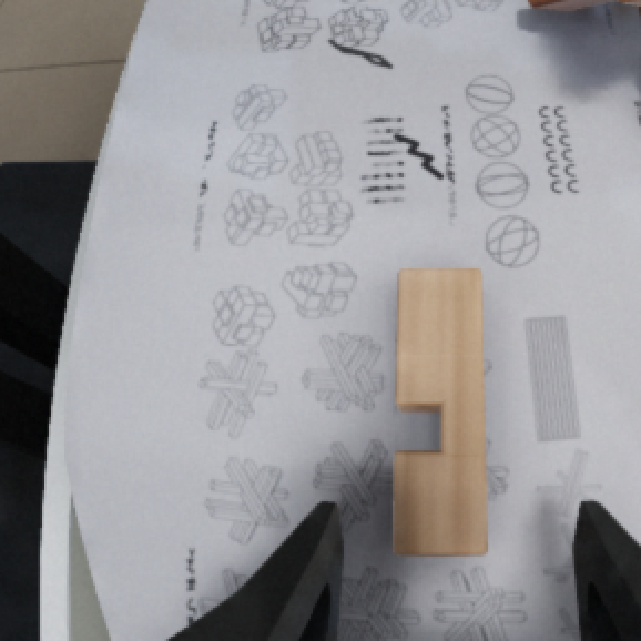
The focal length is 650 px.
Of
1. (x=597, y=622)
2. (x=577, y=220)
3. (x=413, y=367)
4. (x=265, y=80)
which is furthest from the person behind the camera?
(x=265, y=80)

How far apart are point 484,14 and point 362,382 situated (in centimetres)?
12.2

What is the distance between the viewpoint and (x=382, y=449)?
149mm

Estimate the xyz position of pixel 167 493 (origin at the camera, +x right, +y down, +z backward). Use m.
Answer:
(-0.038, 0.043, -0.155)

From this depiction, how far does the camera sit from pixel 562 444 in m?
0.14

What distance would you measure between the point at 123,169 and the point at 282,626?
0.15 meters

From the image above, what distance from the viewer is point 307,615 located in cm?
9.2

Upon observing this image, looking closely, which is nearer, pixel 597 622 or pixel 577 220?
pixel 597 622

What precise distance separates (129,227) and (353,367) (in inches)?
3.01

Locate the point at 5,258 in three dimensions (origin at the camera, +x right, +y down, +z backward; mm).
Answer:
(-244, -36, -464)

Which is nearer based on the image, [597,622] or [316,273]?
[597,622]

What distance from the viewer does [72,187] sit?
78.7 centimetres

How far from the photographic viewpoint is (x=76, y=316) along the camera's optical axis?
0.574 feet

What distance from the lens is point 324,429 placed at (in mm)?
153

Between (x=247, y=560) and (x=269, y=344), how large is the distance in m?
0.05

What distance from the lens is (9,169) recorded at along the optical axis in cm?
81.9

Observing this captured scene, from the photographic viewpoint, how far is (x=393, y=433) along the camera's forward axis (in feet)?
0.49

